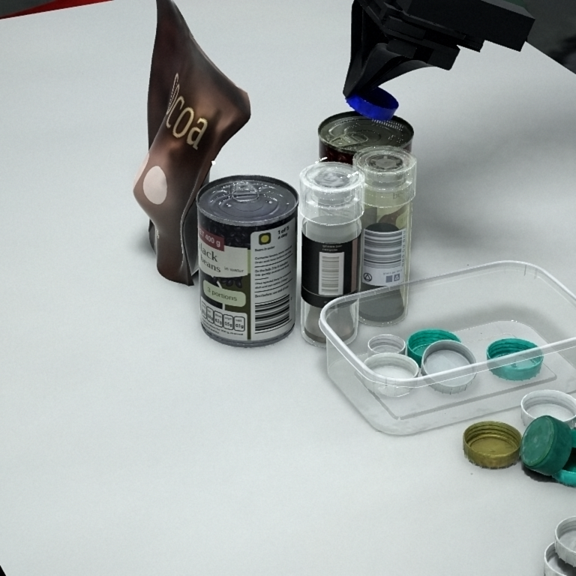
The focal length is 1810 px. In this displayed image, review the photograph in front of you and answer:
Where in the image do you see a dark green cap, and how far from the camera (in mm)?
[547,455], 1189 mm

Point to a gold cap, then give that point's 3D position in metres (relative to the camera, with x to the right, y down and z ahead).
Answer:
[484, 442], at (0.134, 0.105, 1.241)

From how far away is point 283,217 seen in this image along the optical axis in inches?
51.17

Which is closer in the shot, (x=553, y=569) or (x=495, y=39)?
(x=553, y=569)

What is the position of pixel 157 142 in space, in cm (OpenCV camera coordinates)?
(-10.0, -11.2, 139.3)

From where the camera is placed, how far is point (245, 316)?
4.367ft

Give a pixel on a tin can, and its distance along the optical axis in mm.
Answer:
[261, 309], 1329 mm

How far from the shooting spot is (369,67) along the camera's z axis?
1.346 meters

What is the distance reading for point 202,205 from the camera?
131.9cm

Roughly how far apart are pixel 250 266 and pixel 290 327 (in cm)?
7.2

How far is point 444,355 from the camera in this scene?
1.307 meters

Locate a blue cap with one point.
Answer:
[365,106]

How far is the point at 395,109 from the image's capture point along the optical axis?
1.393 metres

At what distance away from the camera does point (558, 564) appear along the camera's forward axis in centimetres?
112.9

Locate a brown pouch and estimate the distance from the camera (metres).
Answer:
(204, 104), 1.358 metres

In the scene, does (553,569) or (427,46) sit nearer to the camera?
(553,569)

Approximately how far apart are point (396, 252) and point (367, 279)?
32mm

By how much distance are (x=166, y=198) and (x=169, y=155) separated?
0.113 ft

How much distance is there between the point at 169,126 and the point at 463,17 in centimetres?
26.6

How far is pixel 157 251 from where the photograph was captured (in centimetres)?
144.9

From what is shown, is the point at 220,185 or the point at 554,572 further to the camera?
the point at 220,185

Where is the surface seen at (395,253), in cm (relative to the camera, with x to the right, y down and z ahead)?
(8.0, -2.5, 134.1)
